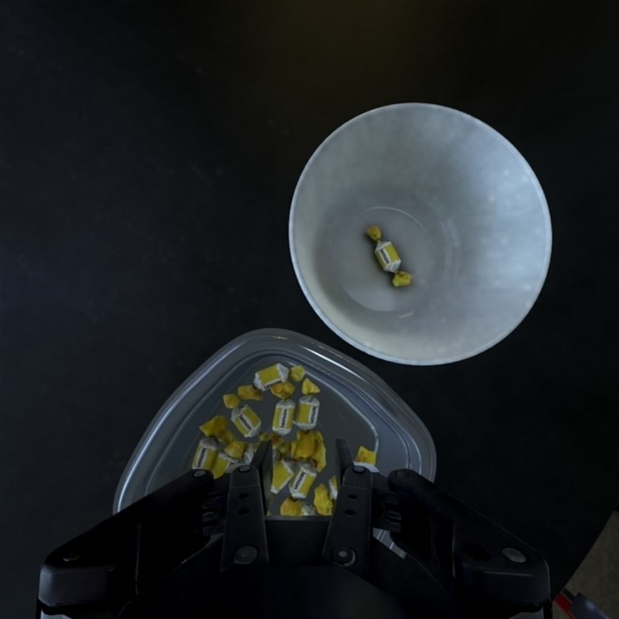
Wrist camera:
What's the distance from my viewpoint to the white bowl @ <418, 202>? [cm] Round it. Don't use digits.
Twenty-three centimetres
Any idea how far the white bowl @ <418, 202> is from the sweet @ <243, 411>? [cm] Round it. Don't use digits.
Twenty-two centimetres
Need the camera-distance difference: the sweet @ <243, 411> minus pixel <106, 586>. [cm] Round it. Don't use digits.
Fourteen centimetres
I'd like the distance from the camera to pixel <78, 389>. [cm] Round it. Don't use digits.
Twenty-two centimetres
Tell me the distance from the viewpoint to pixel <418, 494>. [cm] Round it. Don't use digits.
Eleven centimetres
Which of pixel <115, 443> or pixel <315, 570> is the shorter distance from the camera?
Pixel <315, 570>
